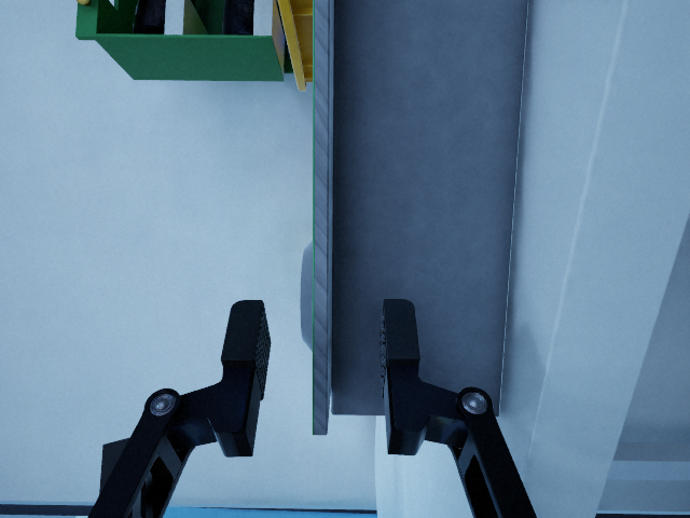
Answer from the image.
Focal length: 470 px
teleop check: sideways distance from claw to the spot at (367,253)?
Right 0.5 inches
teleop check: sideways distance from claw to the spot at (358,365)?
Right 0.4 inches
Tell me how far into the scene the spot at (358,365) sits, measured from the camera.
6.0 inches
